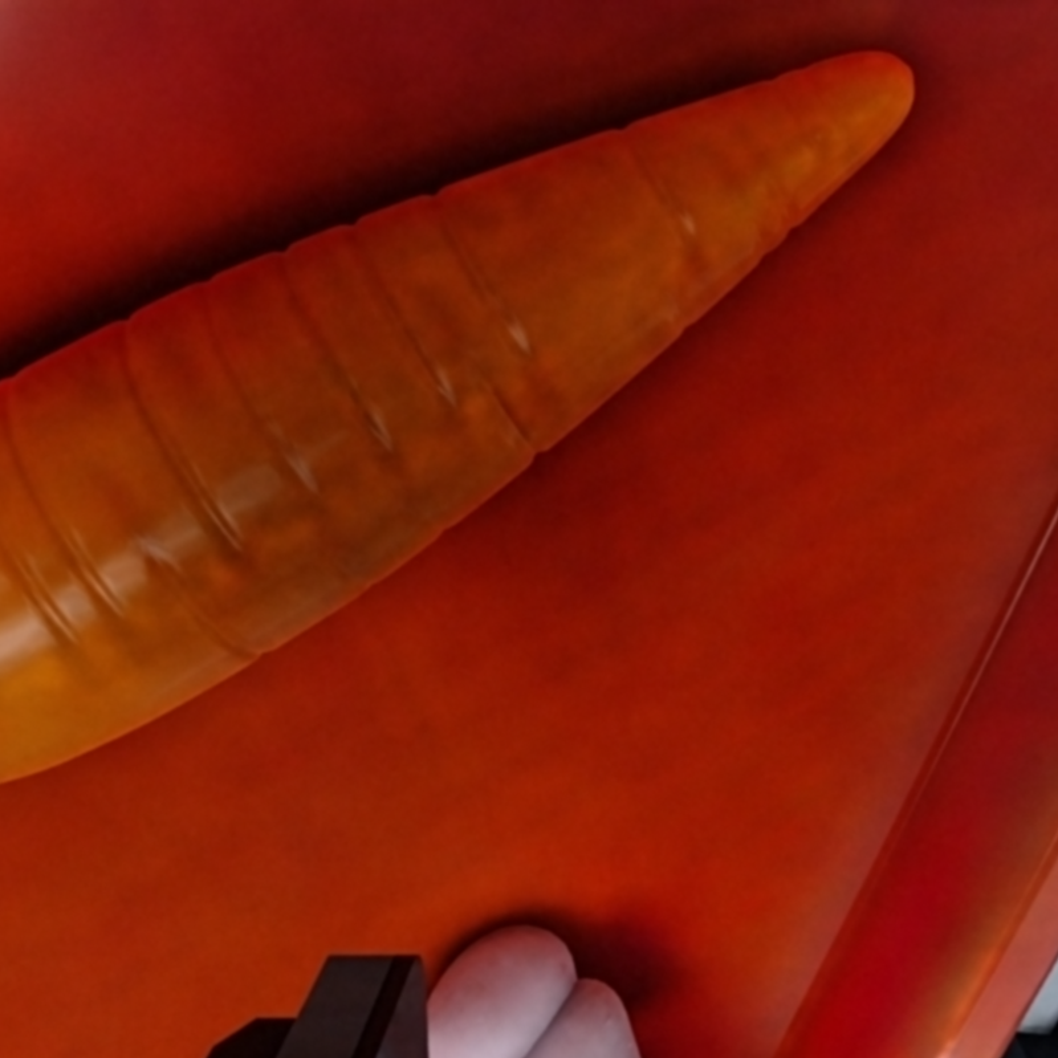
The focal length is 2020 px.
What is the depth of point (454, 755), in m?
0.208
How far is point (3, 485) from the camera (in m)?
0.152
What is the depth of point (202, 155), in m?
0.166
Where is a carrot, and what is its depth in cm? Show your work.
Pixel: (157, 500)
Opposite edges: (302, 240), (454, 524)
Apparent size = √((454 − 302)² + (524 − 240)²) = 322 px
Physical size ≈ 2.5 cm
Distance = focal length × physical size ÷ apparent size = 2020 × 2.5 ÷ 322 = 15.7 cm
